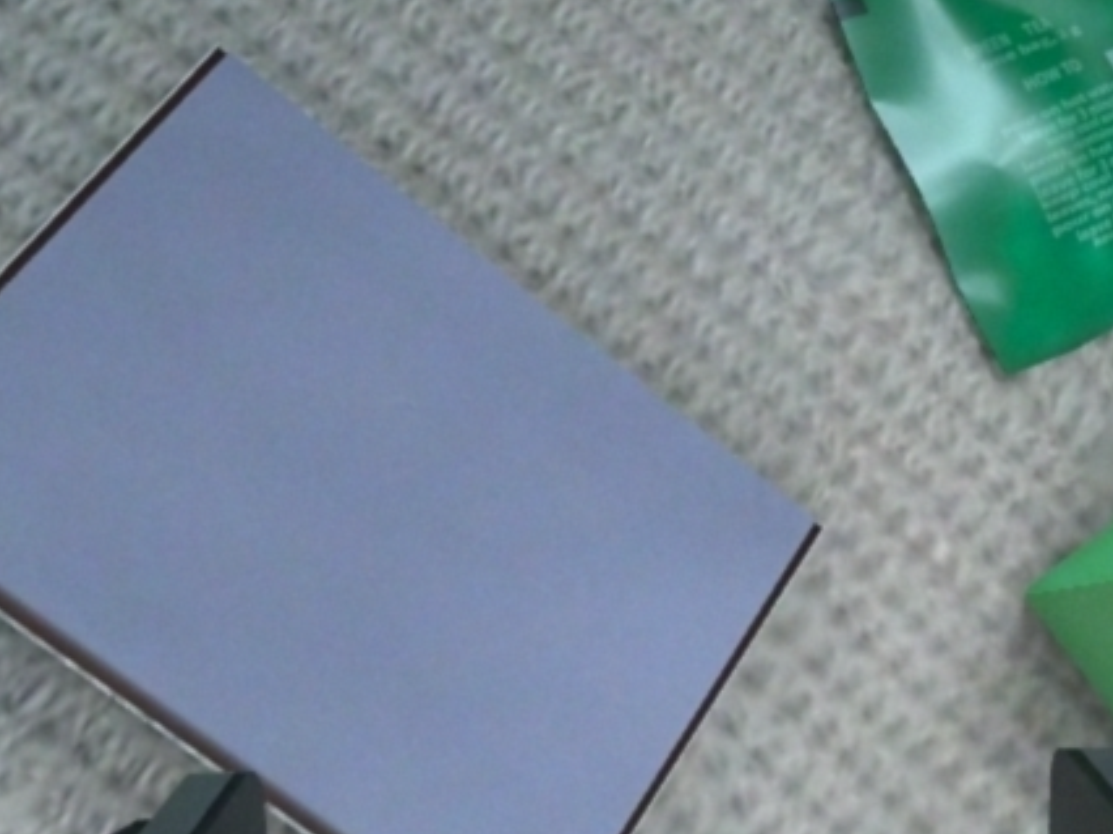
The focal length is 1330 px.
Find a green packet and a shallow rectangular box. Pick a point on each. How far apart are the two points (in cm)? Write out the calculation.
Green packet: at (1041, 155), depth ≈ 29.9 cm
Shallow rectangular box: at (419, 450), depth ≈ 21.6 cm
Difference in the image plane ≈ 14.6 cm
Depth difference = 29.9 - 21.6 = 8.3 cm
Straight-line distance = sqrt(difference in the image plane^2 + depth difference^2) = sqrt(14.6^2 + 8.3^2) = 16.8 cm
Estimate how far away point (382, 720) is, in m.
0.208
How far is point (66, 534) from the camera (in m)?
0.200
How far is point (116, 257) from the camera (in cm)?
20.8
